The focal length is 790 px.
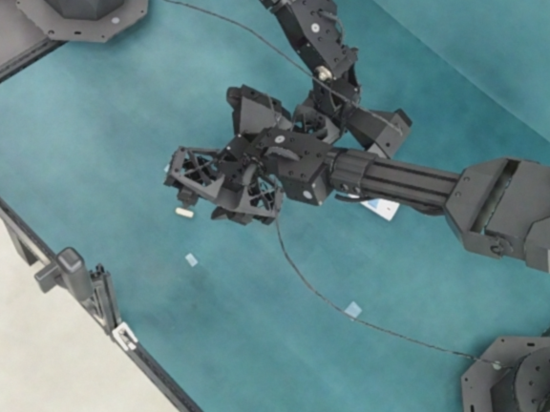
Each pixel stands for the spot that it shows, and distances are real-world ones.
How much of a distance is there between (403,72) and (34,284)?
102.8 cm

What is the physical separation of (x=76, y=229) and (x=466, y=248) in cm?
60.0

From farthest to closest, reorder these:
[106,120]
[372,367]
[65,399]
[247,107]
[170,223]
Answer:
[65,399]
[106,120]
[170,223]
[372,367]
[247,107]

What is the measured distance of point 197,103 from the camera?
1242 millimetres

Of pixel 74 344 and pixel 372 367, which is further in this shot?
pixel 74 344

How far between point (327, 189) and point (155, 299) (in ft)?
1.167

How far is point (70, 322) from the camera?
1.811 meters

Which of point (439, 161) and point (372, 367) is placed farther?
point (439, 161)

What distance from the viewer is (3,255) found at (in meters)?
1.878

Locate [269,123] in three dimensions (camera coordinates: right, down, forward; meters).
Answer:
(-0.007, -0.104, 0.993)

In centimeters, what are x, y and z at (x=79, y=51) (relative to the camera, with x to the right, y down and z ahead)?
(-31.0, -24.6, 126.5)

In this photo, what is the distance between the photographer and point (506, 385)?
96.9 centimetres

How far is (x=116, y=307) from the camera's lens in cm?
100.4

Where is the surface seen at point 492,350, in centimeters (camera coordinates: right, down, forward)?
(29.3, 19.5, 104.8)

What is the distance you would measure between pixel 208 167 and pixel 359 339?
1.044ft

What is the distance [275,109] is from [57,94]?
407mm

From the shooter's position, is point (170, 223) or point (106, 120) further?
point (106, 120)

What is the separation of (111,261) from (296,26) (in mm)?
413

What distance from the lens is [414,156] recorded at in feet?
4.041

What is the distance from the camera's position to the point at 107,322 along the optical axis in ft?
3.346

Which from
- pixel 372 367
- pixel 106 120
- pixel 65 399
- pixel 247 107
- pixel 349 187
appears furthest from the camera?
pixel 65 399

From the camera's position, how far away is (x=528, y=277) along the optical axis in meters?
1.146

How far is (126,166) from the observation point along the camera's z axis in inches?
46.27
